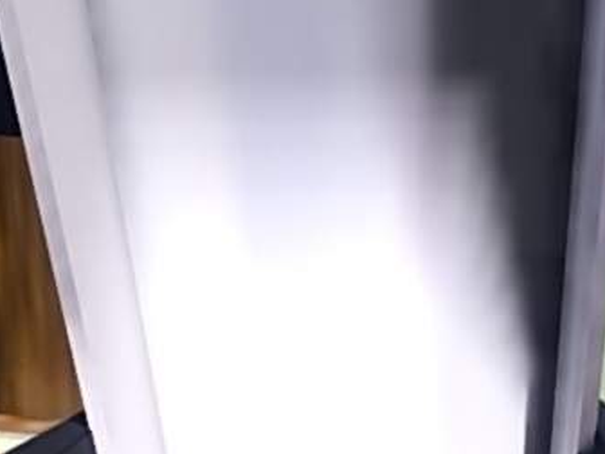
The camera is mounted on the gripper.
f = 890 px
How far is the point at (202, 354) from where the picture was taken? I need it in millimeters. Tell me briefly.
About 112 mm from the camera.

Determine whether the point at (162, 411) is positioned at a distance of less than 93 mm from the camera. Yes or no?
No.

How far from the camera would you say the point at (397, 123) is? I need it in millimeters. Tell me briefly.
97 mm.

